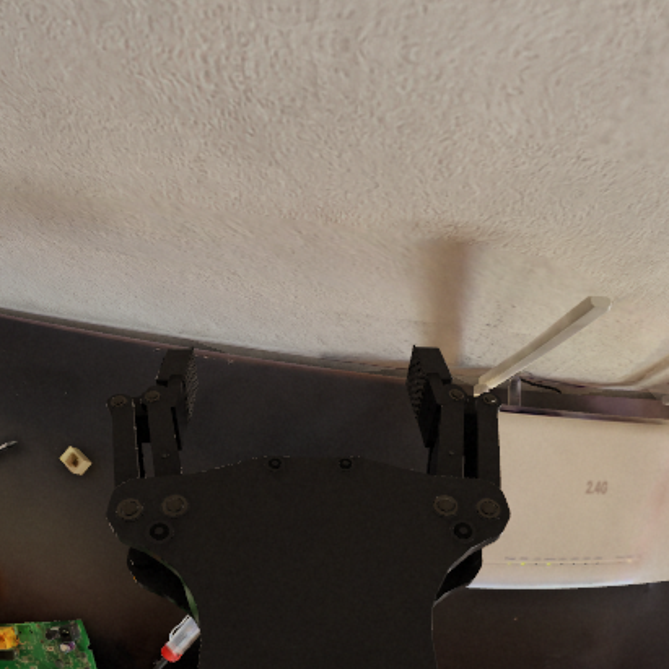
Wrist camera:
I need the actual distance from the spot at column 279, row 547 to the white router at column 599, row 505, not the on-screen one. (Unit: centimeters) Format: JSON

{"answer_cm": 31.1}

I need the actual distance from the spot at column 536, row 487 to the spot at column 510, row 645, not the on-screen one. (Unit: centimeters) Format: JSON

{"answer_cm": 12.6}

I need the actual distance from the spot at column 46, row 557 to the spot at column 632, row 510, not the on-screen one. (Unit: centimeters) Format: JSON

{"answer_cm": 43.6}

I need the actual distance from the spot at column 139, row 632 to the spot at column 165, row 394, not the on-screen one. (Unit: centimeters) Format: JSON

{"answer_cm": 27.1}

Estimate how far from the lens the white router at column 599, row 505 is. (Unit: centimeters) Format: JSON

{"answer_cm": 31.6}

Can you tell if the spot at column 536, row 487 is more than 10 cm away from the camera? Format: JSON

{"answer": true}

